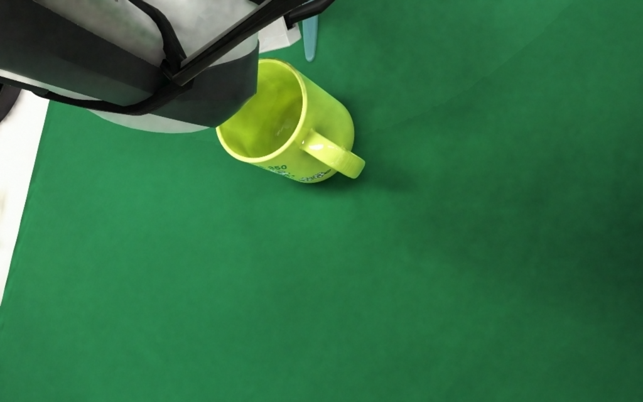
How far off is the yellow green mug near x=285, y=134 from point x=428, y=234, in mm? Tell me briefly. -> Close to 169 millimetres.
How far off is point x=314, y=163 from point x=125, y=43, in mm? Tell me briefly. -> Close to 315 millimetres.
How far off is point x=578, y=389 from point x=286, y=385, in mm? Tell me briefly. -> Close to 239 millimetres.
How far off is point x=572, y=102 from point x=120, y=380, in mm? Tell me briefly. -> Close to 501 millimetres.
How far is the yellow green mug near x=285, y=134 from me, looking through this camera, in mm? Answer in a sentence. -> Its depth is about 562 millimetres.
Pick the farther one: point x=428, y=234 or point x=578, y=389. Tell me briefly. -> Point x=428, y=234, by depth.
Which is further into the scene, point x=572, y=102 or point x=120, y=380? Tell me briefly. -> point x=120, y=380
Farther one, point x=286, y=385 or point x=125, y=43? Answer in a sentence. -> My answer is point x=286, y=385.
